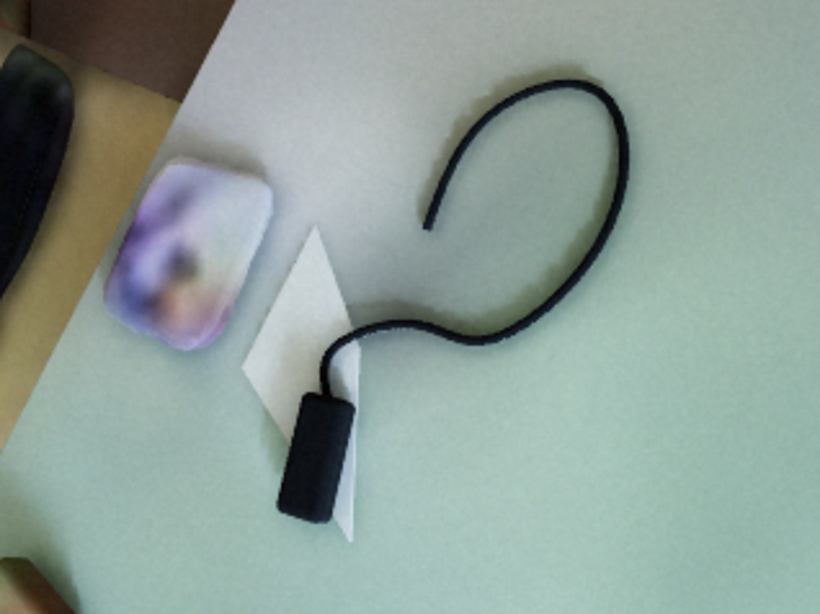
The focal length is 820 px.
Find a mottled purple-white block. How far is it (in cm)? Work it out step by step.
Location: (153, 285)
Edge pixels: (152, 336), (224, 165)
Size in the image = √((224 - 152)² + (336 - 165)²) = 186 px
Real size ≈ 12.9 cm
Depth = focal length · real size / size in the image = 820 · 12.9 / 186 = 56.9 cm
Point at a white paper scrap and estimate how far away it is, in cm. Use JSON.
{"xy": [297, 367], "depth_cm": 51.3}
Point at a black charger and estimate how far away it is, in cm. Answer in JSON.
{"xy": [326, 442], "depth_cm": 46.3}
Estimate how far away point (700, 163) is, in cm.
44.6
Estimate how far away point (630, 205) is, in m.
0.456
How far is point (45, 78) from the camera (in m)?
0.939
